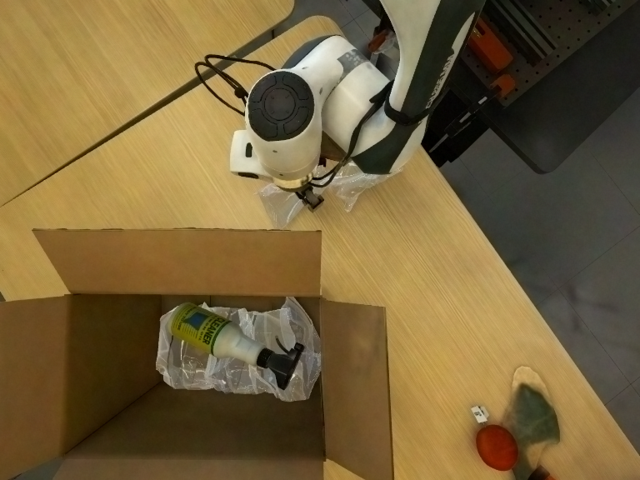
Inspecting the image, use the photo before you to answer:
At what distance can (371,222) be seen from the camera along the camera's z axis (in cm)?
71.0

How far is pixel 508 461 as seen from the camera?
2.014 ft

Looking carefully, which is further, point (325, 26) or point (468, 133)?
point (468, 133)

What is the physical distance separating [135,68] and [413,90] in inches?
27.43

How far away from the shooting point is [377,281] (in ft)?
2.301

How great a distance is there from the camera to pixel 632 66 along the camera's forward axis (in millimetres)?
614

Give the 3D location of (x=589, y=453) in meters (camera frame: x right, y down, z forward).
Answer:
(0.553, 0.439, 0.682)

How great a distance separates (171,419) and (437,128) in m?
1.513

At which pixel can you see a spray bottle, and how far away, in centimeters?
[220, 337], 56.8 centimeters

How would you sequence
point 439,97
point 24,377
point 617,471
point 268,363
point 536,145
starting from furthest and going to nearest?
point 617,471 → point 536,145 → point 268,363 → point 24,377 → point 439,97

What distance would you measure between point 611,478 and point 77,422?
97.9cm

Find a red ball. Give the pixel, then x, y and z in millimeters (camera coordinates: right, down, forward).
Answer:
[493, 445], at (326, 385, 623)

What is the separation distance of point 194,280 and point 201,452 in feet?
0.732

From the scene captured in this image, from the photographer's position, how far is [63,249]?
0.386m

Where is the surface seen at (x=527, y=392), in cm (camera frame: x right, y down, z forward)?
(42.6, 31.3, 68.1)

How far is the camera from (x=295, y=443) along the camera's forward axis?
45.3 cm

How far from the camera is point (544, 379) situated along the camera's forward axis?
0.692 metres

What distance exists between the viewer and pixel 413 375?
688 mm

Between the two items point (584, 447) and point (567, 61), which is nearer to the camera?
point (567, 61)
